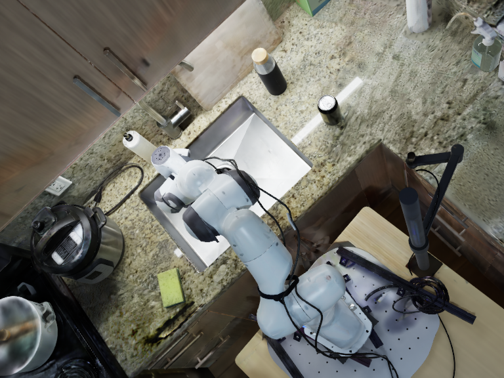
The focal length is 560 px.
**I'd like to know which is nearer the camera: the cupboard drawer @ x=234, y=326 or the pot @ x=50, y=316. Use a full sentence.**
When the cupboard drawer @ x=234, y=326 and the pot @ x=50, y=316 are compared by distance to the camera, the closer is the pot.

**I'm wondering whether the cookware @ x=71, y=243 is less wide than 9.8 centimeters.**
No.

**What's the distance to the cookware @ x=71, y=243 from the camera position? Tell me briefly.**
The cookware @ x=71, y=243 appears at a camera distance of 175 centimeters.

